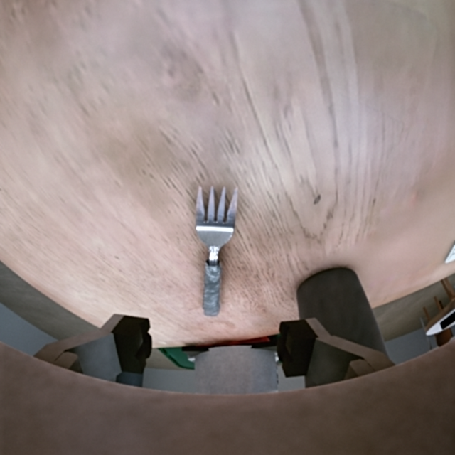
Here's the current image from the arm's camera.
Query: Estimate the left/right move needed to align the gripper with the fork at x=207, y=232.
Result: 0.6 cm left.
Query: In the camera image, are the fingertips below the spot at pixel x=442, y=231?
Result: Yes.
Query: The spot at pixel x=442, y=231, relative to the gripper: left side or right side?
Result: Right.
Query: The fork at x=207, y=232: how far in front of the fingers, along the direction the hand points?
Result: 7.4 cm.
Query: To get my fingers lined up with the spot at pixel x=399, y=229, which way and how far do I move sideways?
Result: 16.0 cm right.
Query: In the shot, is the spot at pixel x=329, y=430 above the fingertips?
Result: No.
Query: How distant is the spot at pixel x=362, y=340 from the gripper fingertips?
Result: 12.7 cm.
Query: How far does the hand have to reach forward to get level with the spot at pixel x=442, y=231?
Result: 7.6 cm.
